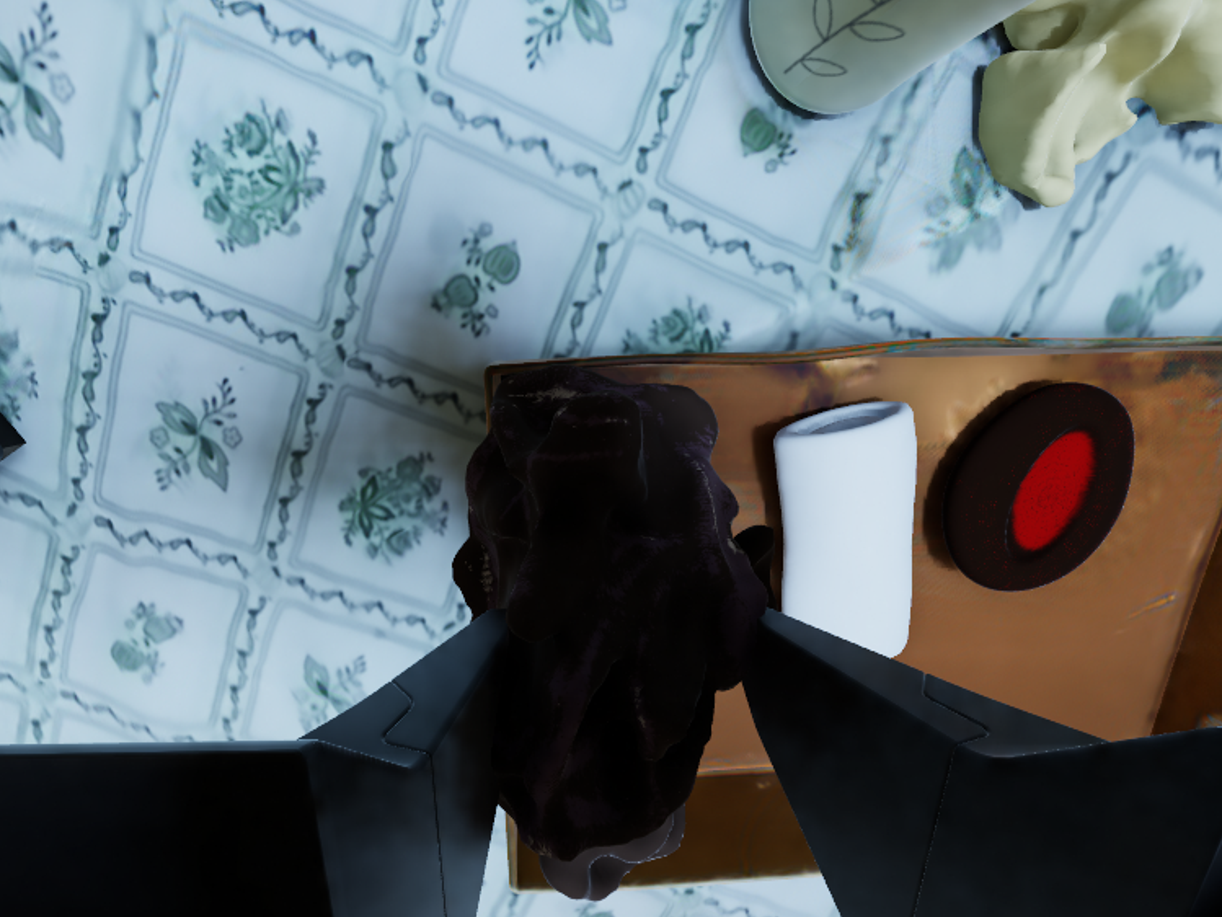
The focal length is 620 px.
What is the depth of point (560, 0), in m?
0.216
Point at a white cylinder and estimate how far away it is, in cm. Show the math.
Pixel: (837, 558)
Opposite edges: (783, 529), (912, 529)
Size in the image = 912 - 783 = 129 px
Actual size ≈ 5.1 cm
Distance = focal length · actual size / size in the image = 620 · 5.1 / 129 = 24.5 cm
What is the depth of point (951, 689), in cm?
7.1
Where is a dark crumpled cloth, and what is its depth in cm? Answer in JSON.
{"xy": [648, 656], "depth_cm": 8.8}
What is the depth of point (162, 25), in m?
0.215
